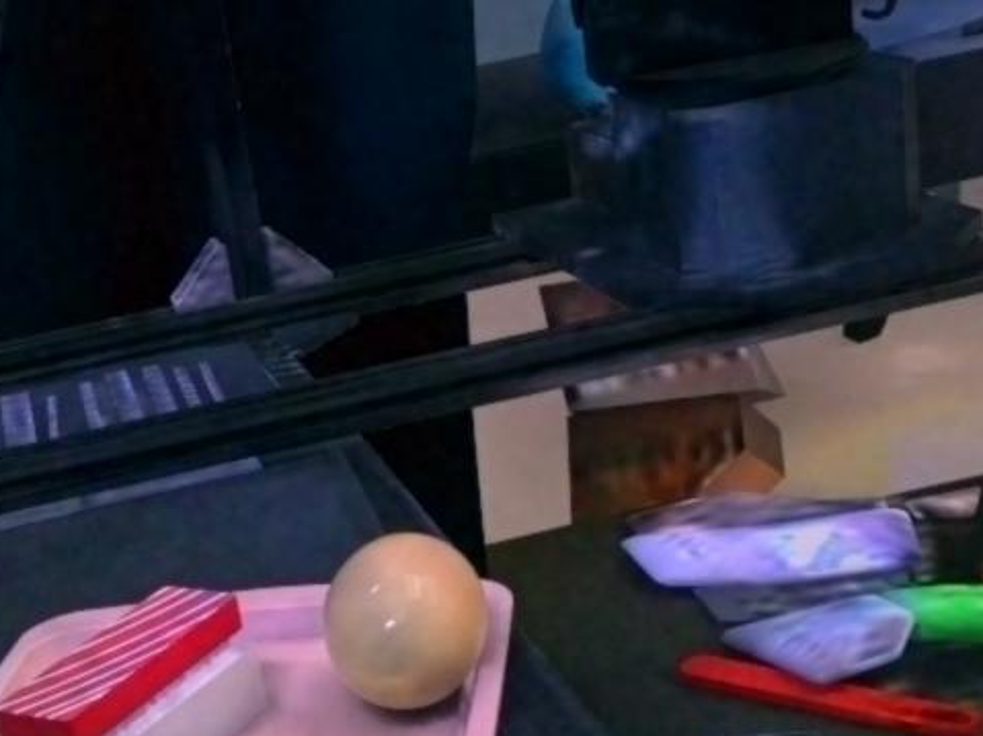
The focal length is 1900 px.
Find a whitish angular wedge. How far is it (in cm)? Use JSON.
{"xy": [883, 626], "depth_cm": 98.8}
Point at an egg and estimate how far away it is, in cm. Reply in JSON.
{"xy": [411, 601], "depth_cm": 48.2}
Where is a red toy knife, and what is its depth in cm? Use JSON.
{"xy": [893, 712], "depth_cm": 94.6}
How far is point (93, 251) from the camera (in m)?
0.922
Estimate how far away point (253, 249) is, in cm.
88.1
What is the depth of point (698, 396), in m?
1.287
